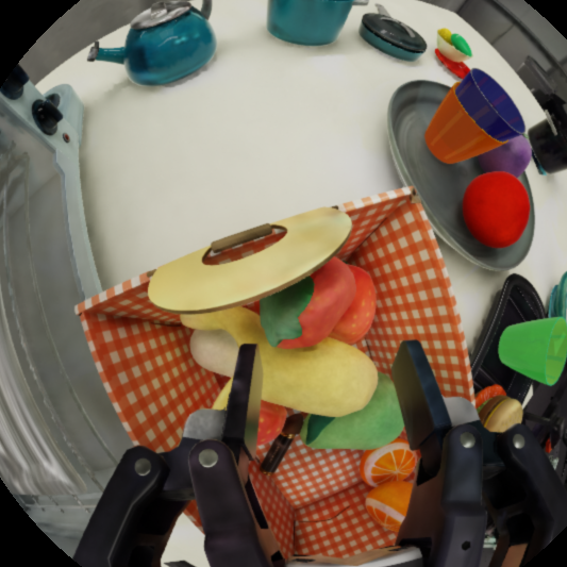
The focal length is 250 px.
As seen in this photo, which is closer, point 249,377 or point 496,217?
point 249,377

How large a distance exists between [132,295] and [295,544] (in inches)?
9.79

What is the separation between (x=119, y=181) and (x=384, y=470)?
352 millimetres

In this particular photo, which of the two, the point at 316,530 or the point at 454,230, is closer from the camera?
the point at 316,530

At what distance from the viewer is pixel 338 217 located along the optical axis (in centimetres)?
9.1

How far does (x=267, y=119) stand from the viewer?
0.208 meters

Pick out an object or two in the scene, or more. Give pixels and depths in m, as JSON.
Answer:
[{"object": "teal kettle", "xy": [176, 48], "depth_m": 0.159}, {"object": "plush apple", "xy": [498, 227], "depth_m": 0.161}, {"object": "blue cup", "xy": [497, 121], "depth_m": 0.119}, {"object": "teal pot", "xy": [292, 19], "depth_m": 0.177}, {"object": "toy watermelon slice", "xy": [565, 287], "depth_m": 0.204}]

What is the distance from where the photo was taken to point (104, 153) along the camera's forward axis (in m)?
0.190

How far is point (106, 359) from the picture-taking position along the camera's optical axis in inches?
3.67

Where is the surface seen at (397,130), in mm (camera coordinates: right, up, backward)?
(122, 169, -215)

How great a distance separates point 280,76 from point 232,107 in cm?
7.6

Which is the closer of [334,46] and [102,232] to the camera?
[102,232]

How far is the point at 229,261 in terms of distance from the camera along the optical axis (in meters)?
0.107

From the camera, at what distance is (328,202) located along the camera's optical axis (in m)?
0.208

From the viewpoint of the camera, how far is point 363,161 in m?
0.215

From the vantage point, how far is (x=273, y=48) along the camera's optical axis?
0.218 metres

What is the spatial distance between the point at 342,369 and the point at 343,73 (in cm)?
32.4

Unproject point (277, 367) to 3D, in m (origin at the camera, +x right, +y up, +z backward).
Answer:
(-0.004, -0.043, -0.121)
